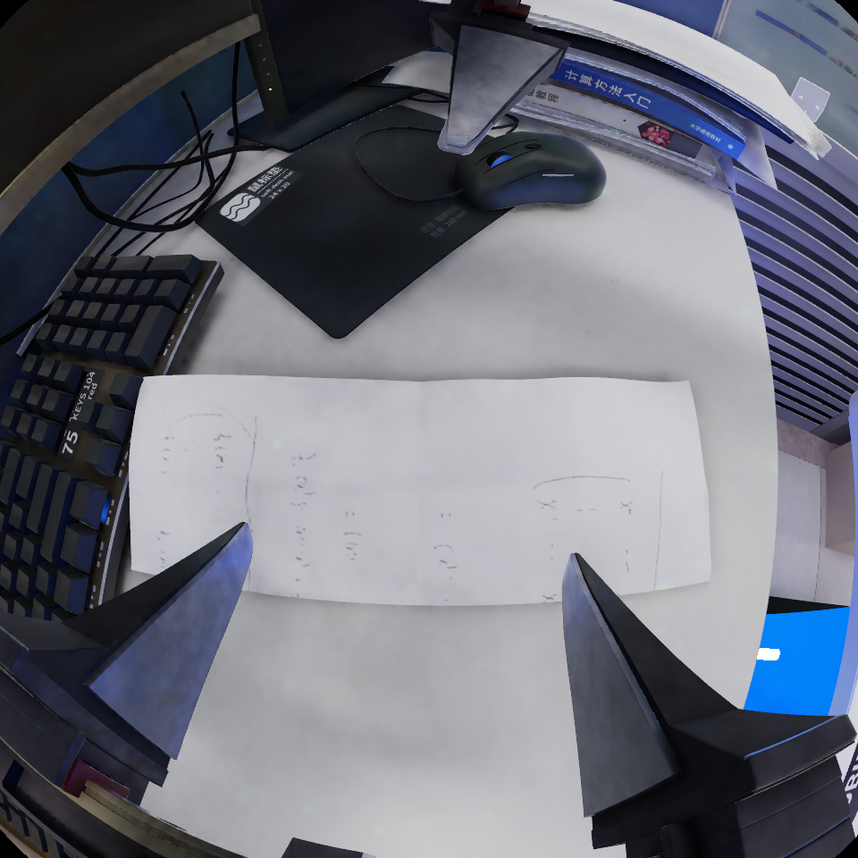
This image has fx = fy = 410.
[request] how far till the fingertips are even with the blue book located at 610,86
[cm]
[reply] about 29.3 cm
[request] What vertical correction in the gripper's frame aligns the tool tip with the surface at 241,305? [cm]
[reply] up by 4.0 cm
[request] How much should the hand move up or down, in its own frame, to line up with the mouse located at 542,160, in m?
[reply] up by 0.133 m
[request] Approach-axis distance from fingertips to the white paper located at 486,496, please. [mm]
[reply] about 71 mm
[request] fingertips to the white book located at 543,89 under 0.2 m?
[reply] no
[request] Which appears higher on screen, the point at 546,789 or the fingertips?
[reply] the fingertips
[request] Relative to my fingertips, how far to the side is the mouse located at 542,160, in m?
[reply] right by 0.065 m
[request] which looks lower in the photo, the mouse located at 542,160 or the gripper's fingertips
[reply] the gripper's fingertips
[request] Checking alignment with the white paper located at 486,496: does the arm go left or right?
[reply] right
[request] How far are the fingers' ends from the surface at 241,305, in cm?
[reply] about 20.7 cm
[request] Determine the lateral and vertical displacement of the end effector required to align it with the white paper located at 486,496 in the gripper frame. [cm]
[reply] right by 2.7 cm and down by 3.2 cm
